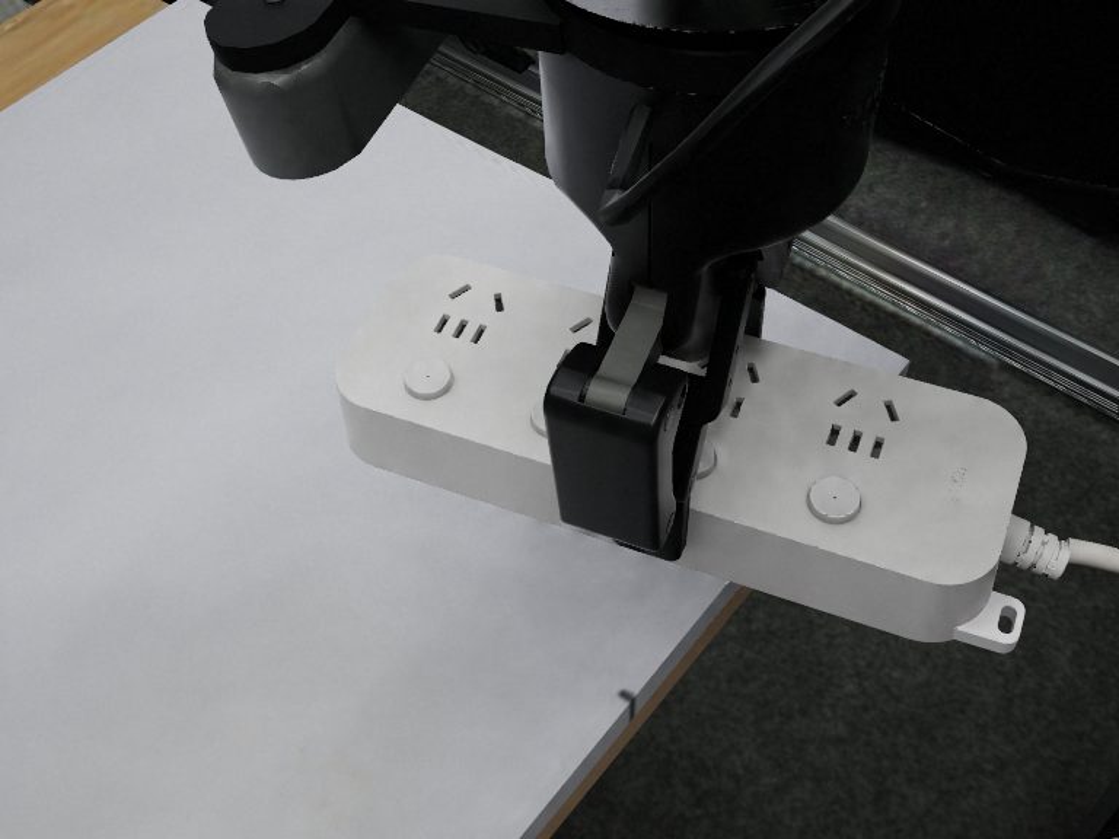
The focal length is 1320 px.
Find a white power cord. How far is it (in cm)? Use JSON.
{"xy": [1105, 560], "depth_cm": 36.7}
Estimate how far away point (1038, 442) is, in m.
1.423
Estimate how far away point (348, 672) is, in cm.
52.4
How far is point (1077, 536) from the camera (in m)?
1.347
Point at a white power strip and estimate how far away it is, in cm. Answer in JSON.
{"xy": [899, 552], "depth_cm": 35.5}
